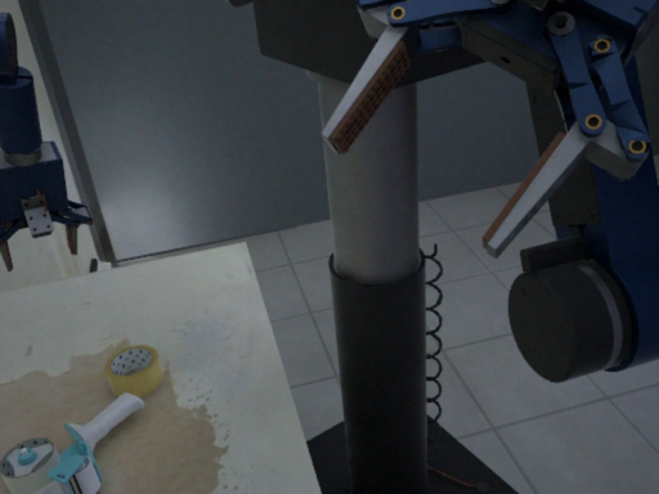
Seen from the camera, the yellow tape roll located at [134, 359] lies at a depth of 121.1 centimetres.
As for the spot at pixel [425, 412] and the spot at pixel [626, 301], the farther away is the spot at pixel [425, 412].
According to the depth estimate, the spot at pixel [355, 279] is 99.2 centimetres from the camera.
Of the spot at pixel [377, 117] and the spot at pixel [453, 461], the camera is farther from the spot at pixel [453, 461].
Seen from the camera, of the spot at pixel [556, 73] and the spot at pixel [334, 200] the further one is the spot at pixel [334, 200].
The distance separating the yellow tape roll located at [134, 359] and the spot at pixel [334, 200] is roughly 54.2 centimetres.
